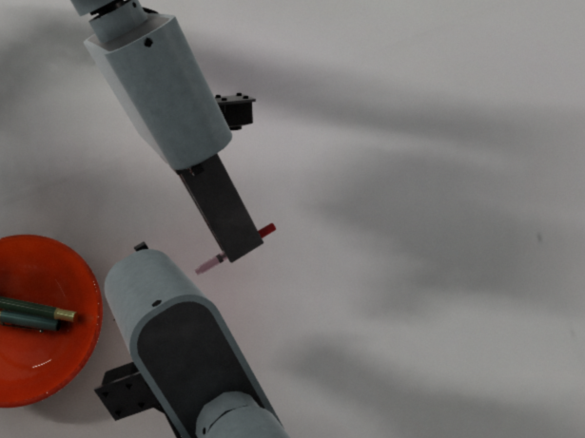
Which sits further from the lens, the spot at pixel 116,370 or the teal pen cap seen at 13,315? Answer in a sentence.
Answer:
Of the teal pen cap seen at 13,315 and the spot at pixel 116,370, the camera is farther from the teal pen cap seen at 13,315.
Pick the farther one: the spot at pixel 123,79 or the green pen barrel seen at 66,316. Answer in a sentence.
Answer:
Out of the spot at pixel 123,79 and the green pen barrel seen at 66,316, the one further from the camera is the green pen barrel seen at 66,316.
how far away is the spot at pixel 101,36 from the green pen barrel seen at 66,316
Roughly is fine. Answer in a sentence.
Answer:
From the green pen barrel seen at 66,316 to the spot at pixel 101,36 it is 11 in.
